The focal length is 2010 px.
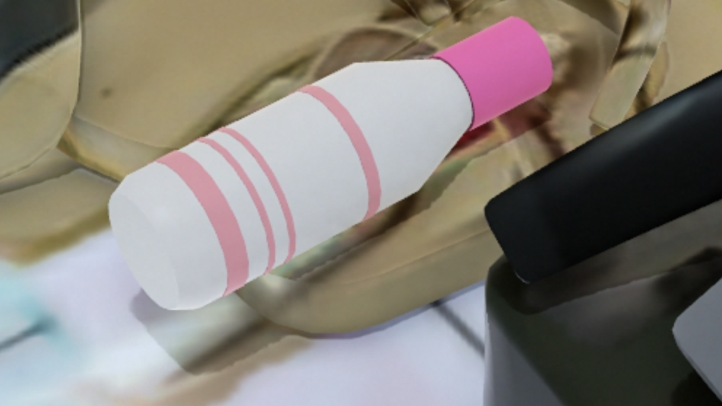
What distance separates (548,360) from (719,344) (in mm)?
48

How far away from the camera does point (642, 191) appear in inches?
18.01

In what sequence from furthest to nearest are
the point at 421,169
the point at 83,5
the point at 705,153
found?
the point at 83,5, the point at 421,169, the point at 705,153

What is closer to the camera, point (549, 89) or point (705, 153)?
point (705, 153)

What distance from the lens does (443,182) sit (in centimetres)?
56.9

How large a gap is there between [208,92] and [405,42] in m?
0.063

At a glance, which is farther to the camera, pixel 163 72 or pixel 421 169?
pixel 163 72

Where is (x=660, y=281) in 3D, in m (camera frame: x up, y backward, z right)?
(-0.019, -0.472, 0.070)

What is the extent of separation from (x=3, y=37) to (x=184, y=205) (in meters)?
0.095

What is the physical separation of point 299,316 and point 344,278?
0.74 inches

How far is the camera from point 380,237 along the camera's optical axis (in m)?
0.553

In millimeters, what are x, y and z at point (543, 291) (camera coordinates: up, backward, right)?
(-21, -474, 43)

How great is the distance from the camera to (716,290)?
43.6cm

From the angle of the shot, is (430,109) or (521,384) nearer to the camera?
(521,384)

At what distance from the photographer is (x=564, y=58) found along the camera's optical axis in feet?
2.000

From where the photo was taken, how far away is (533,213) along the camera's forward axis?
1.510ft

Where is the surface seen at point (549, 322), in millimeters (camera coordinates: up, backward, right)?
(-28, -469, 44)

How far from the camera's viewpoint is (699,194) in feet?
1.500

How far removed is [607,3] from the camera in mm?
630

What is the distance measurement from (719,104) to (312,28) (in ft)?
0.638

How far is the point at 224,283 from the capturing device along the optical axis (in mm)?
523

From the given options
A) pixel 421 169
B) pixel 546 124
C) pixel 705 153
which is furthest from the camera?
pixel 546 124

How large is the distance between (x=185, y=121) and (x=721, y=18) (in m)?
0.170
